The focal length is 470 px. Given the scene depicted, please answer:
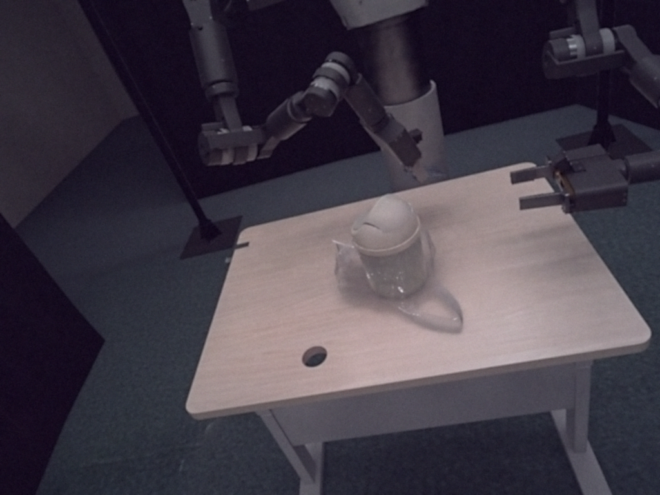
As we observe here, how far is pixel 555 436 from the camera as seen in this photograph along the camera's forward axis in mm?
1270

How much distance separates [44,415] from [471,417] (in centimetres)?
155.4

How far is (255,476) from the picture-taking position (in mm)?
1432

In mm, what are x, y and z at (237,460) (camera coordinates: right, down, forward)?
(-295, 679, 1494)

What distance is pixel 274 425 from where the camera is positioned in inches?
45.67

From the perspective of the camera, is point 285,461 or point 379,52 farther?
point 285,461

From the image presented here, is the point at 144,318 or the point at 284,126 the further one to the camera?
the point at 144,318

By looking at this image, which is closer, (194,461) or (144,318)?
(194,461)

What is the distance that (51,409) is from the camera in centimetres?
179.1

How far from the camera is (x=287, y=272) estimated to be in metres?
1.12

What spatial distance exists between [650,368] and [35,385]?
6.755 ft

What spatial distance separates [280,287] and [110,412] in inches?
46.60

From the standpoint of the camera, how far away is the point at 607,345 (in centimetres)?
72.8

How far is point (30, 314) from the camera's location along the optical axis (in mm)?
1828

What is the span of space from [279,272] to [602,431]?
956mm

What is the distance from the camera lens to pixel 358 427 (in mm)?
1166

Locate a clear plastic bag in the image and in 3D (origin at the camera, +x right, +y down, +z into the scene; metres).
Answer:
[356, 274], at (0.052, 0.053, 0.905)

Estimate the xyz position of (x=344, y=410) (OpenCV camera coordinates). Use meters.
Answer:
(0.035, 0.393, 1.127)
